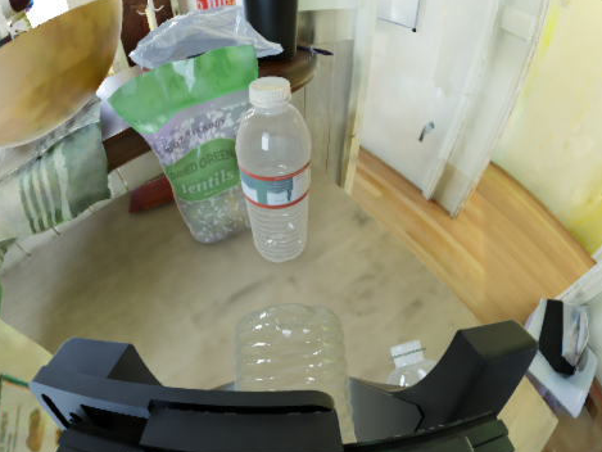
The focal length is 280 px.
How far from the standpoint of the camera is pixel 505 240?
1.474m

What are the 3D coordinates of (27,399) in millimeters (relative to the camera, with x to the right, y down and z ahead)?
(-196, 120, 106)

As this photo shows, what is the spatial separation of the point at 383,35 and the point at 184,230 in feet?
5.151

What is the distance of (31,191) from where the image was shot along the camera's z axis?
184 mm

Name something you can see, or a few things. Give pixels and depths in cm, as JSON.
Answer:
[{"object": "wooden bowl", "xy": [73, 49], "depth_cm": 17.1}, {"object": "plastic bottle", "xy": [279, 143], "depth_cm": 19.6}]

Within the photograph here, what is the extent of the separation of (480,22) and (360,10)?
900 mm

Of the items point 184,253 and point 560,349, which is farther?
point 560,349

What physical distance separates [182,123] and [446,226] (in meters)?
1.619

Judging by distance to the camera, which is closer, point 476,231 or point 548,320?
point 548,320

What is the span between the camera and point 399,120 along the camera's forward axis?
156.6cm

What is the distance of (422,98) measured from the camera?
1351 millimetres

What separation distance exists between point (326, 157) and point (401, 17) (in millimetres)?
1097

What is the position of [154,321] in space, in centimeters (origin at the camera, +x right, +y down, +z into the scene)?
(-16.0, 10.3, 27.0)

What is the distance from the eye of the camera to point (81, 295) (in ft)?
0.925

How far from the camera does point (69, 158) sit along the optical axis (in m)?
0.209

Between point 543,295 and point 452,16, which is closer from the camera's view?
point 452,16

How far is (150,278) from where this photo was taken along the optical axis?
0.997 feet

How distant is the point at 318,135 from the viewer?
651 mm
